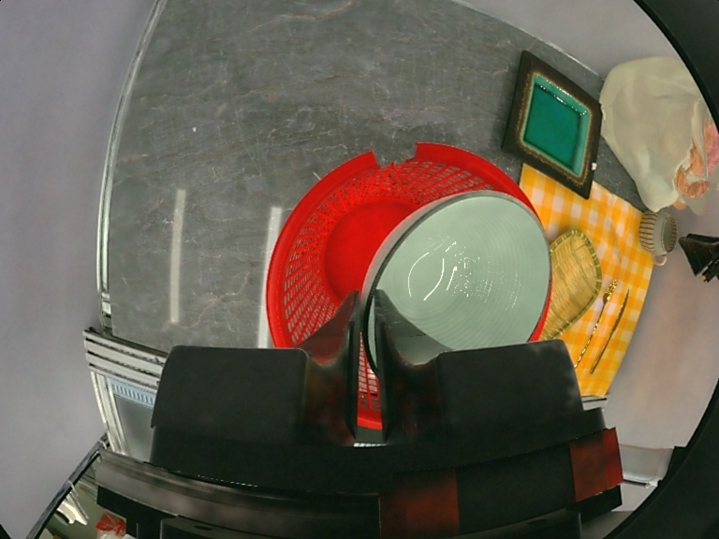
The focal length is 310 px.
In the left-right direction, the red trash bin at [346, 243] is displaced from the claw by 18 mm left.
Along where the gripper points, the separation between its tips and the red trash bin is 219 mm.
